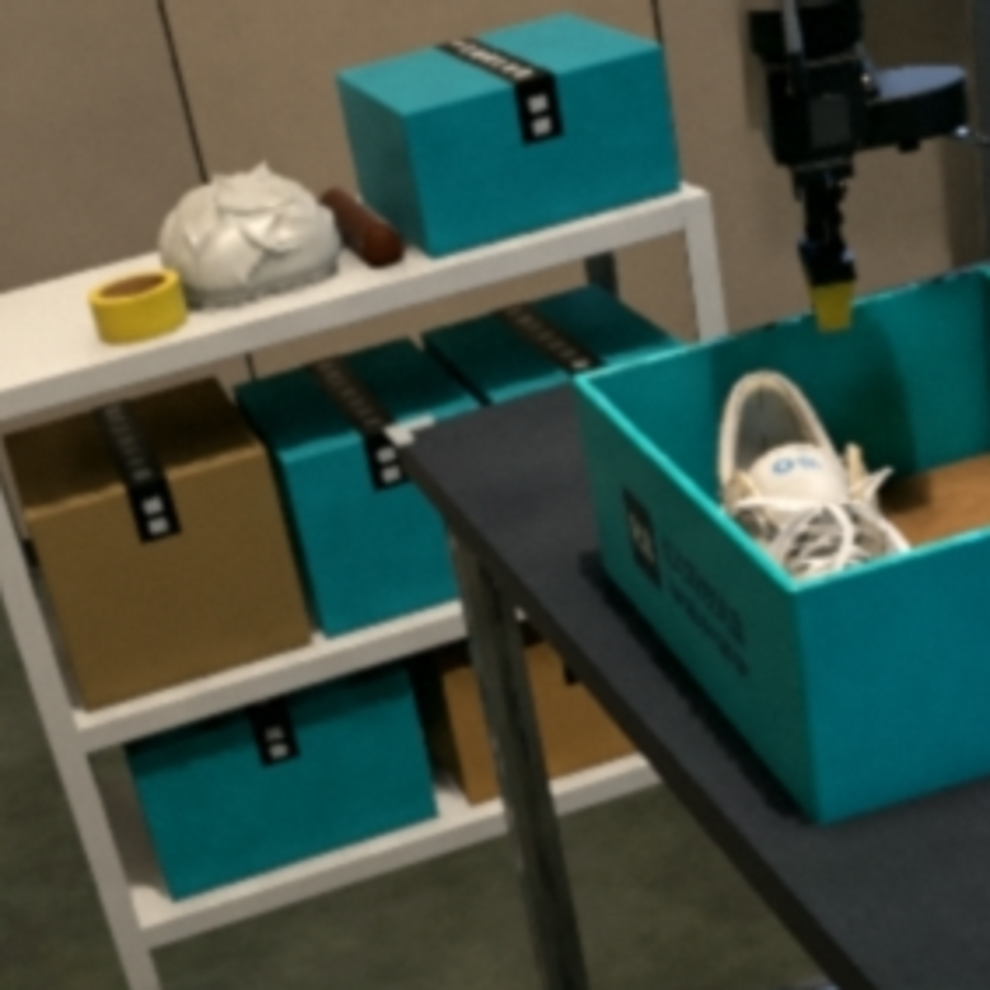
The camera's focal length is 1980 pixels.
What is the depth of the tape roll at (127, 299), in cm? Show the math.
Physical size ~ 10.0 cm
Edges: (94, 320), (181, 295)
Size in the image = sqrt((181 - 94)**2 + (320 - 295)**2) = 91 px
Depth = focal length * physical size / size in the image = 1980 * 10.0 / 91 = 217.6 cm
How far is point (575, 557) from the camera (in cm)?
140.1
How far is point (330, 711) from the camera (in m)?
2.451
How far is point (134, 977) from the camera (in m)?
2.495
